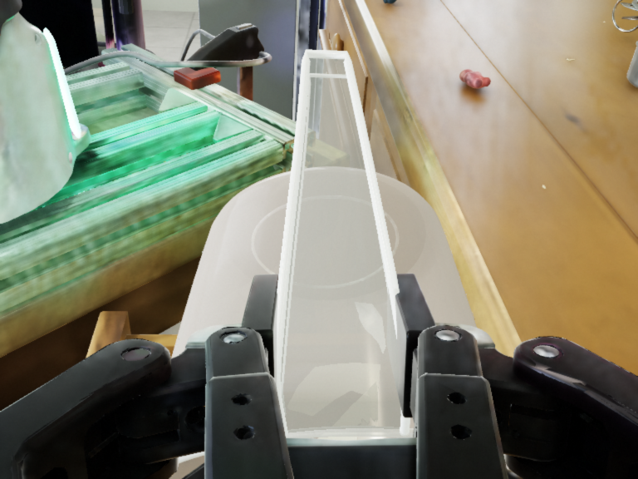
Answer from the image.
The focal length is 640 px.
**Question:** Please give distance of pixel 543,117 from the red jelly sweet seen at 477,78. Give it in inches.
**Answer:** About 2.2 inches

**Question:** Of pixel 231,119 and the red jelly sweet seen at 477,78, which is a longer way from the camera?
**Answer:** Pixel 231,119

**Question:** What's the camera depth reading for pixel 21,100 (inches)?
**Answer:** About 14.9 inches

